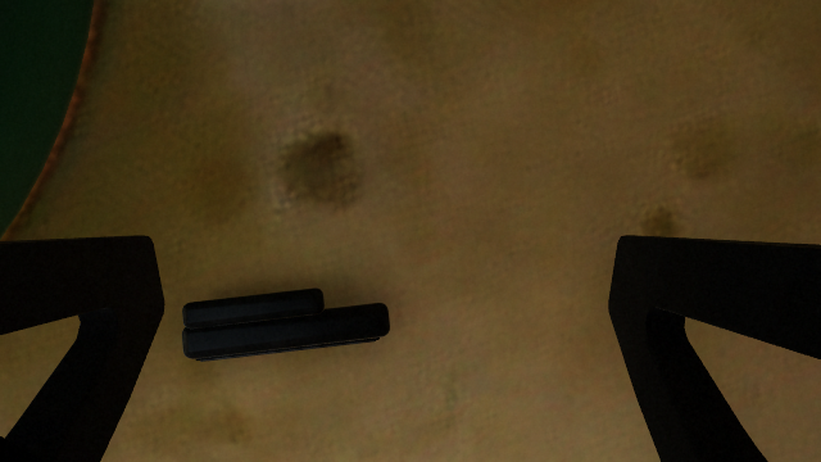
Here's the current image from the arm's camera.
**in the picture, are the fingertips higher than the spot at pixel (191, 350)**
Yes.

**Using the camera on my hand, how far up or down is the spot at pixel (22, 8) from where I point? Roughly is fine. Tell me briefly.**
Shift 4 cm up to line up.

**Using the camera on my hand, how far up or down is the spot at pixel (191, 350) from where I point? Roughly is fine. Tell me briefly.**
Shift 3 cm down to line up.

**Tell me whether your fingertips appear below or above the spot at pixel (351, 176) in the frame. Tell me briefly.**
In the frame, the fingertips are below the spot at pixel (351, 176).

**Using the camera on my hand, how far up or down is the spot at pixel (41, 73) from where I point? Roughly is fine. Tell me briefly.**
Shift 3 cm up to line up.

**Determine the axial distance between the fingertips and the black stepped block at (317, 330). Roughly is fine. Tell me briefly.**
2 cm.

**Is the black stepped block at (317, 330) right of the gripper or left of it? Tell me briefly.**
From what I can see, left.

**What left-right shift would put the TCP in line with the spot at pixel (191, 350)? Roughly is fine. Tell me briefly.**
For the spot at pixel (191, 350): 5 cm to the left.

